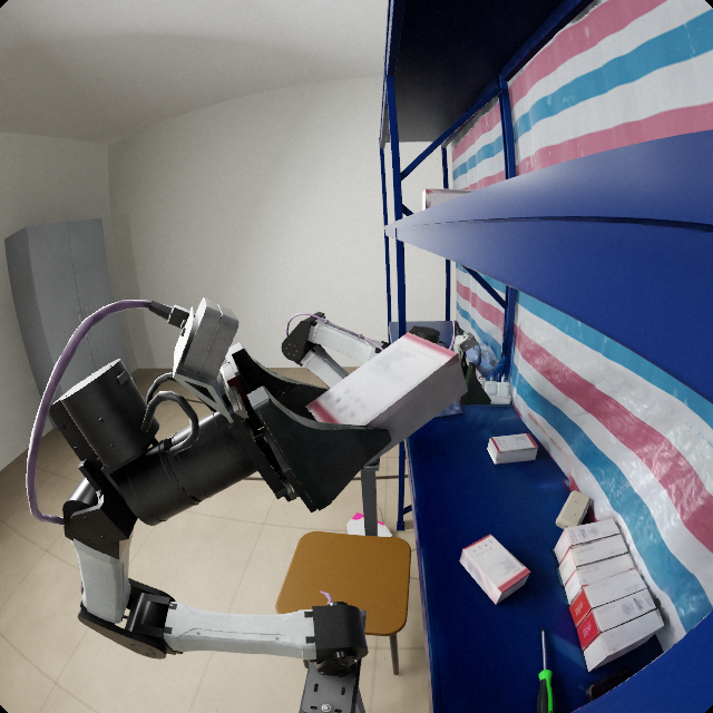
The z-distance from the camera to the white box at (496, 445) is 33.6 in.
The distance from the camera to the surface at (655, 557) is 14.0 in.
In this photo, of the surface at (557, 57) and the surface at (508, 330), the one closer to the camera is the surface at (557, 57).
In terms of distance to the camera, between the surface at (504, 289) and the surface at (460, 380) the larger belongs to the surface at (504, 289).
